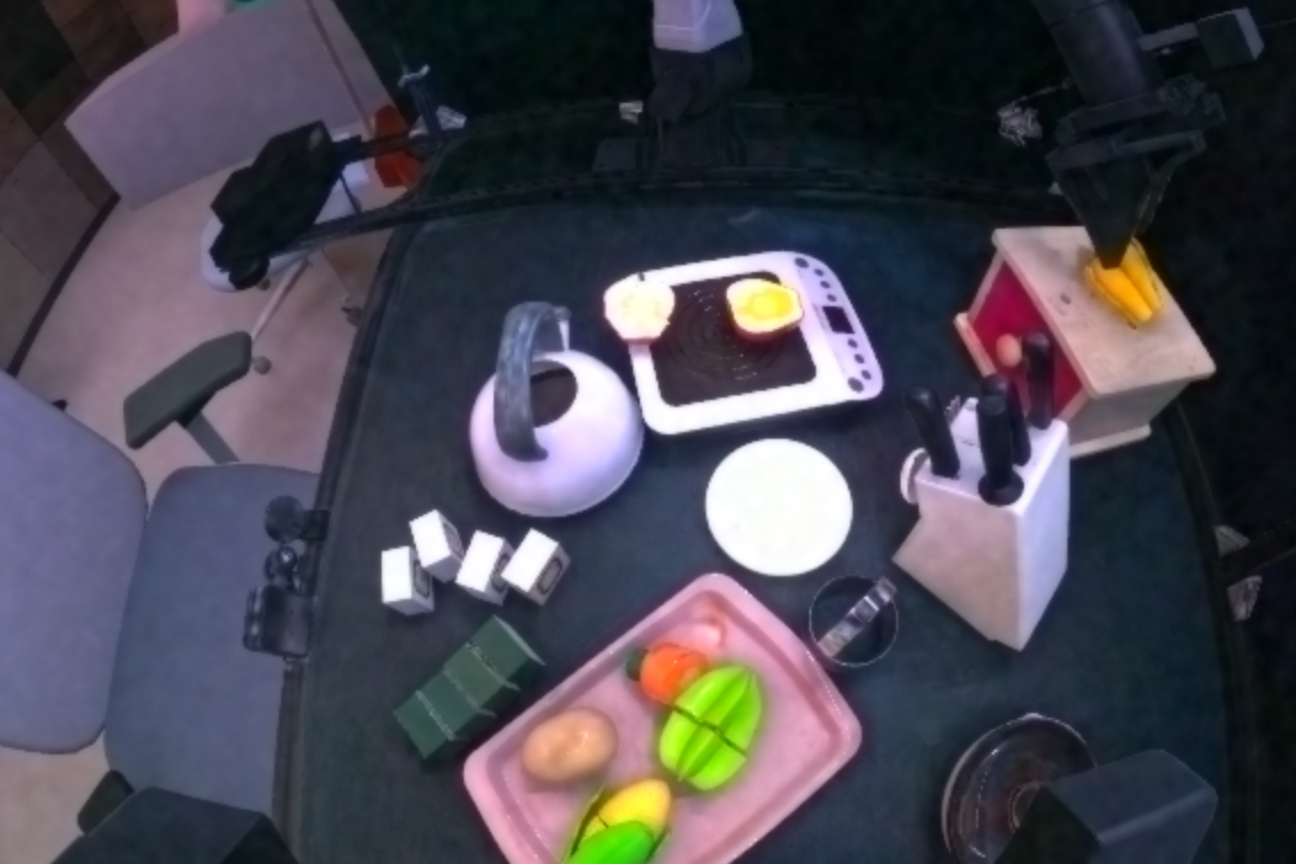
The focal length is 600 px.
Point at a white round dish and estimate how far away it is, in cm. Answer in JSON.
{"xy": [785, 533], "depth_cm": 39.6}
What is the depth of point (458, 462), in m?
0.442
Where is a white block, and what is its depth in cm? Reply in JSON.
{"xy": [531, 561], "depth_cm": 36.7}
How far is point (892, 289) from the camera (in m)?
0.476
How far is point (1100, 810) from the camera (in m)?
0.040
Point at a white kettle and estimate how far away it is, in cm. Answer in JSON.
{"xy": [540, 421], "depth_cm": 44.6}
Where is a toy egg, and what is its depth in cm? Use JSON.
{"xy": [561, 739], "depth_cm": 31.7}
